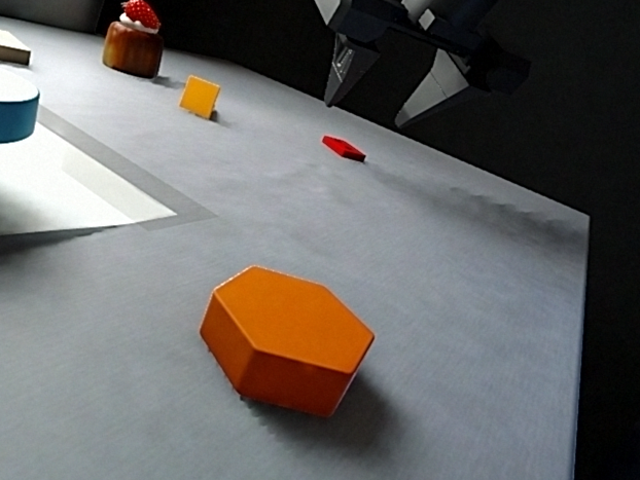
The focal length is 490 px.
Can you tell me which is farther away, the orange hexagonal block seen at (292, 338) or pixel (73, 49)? pixel (73, 49)
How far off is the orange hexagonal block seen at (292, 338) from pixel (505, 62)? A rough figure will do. 35cm
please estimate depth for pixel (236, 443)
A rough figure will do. 11cm
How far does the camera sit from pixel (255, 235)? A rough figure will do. 22cm
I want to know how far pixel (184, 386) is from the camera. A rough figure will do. 12cm
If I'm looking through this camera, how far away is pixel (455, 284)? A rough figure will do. 27cm
